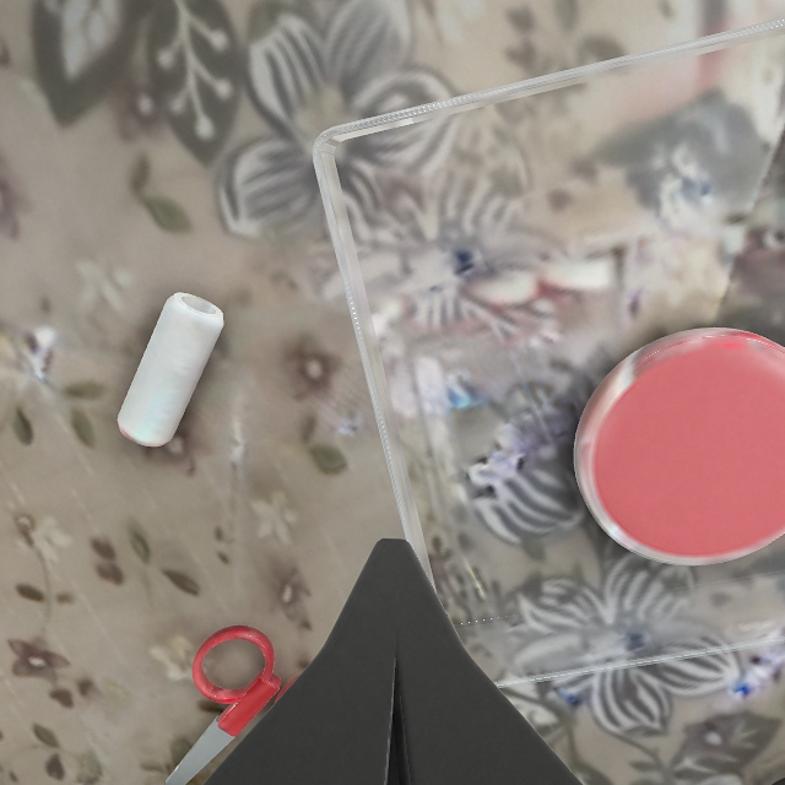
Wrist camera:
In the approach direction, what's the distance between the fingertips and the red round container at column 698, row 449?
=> The red round container: 27 mm.
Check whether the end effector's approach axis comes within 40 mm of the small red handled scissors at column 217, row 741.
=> No
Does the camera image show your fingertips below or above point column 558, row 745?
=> In the camera image, the fingertips are above point column 558, row 745.
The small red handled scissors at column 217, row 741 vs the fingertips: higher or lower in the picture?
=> The small red handled scissors at column 217, row 741 is lower in the picture.
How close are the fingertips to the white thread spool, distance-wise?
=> I'd put it at 55 mm.
